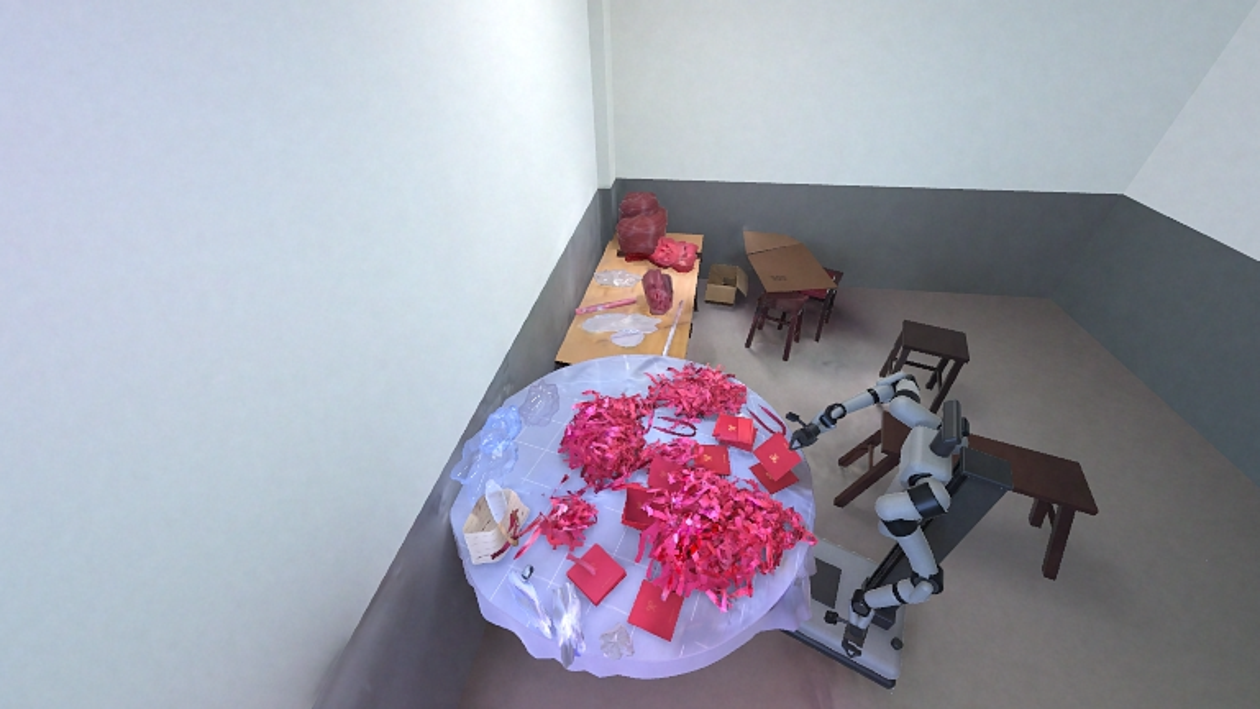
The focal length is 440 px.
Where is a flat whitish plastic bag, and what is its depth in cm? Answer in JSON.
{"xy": [624, 337], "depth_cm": 302.8}
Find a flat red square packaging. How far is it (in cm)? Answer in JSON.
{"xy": [643, 612], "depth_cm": 138.5}
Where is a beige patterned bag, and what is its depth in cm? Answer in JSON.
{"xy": [479, 539], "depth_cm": 145.6}
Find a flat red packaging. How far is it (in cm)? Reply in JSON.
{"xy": [778, 452], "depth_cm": 172.6}
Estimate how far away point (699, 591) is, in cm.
143.3
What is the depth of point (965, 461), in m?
1.335
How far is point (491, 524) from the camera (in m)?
1.610
